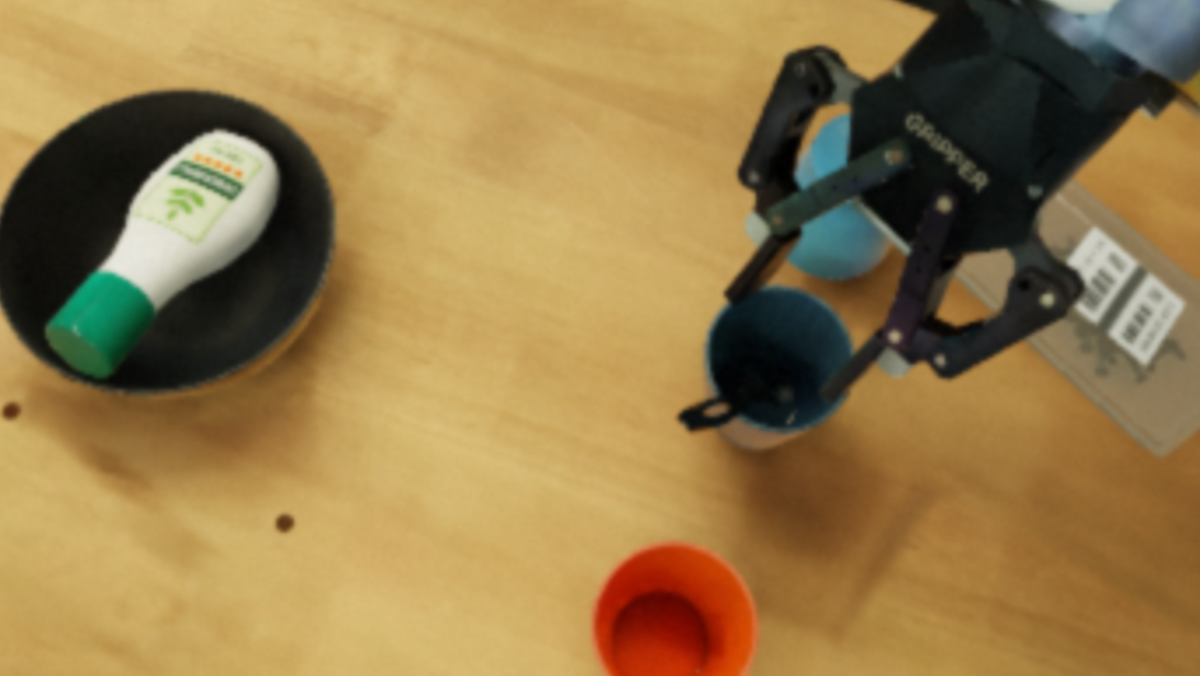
[request] Exceeds 0.05 m in width: the white bottle at (194, 229)?
[reply] Yep
[request] What's the camera's distance to the orange cup at (666, 660)? Roughly is fine.
[reply] 0.64 m
[request] Determine the distance from the white bottle at (194, 229) to the orange cup at (666, 660). Roughly is fine.
[reply] 0.33 m
[request] How far does the camera sit from the white bottle at (194, 229)? Roughly is fine.
[reply] 0.63 m
